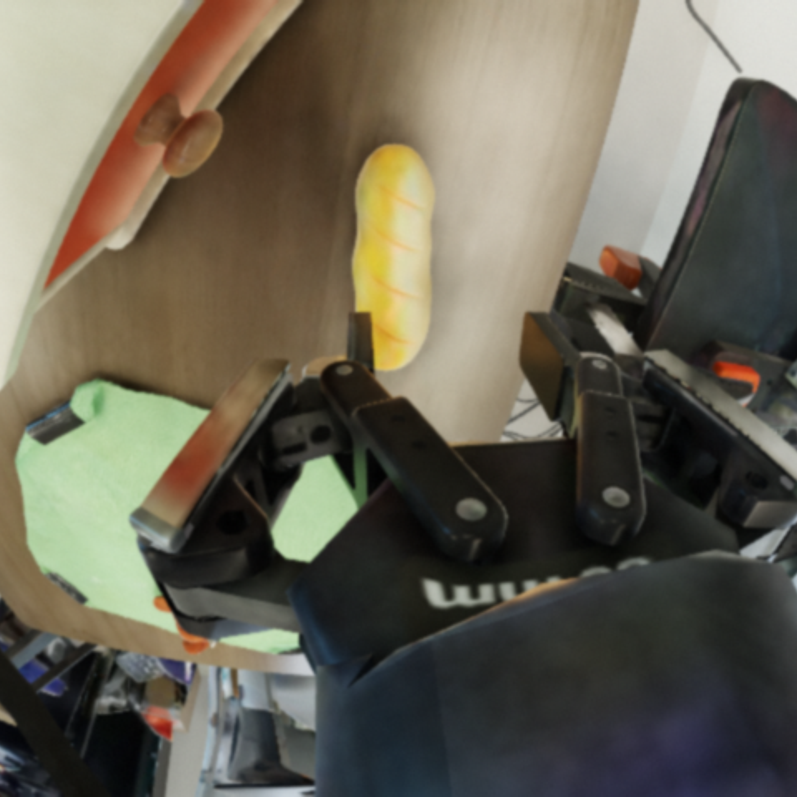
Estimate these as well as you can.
am I lined up on the yellow toy bread at (x=397, y=210) to within 30 mm nope
Is the yellow toy bread at (x=397, y=210) still farther away than 47 mm along the line the tool tip is pointing? nope
Give the horizontal offset in the image from the fingertips to the surface at (x=44, y=465). 246 mm to the left.
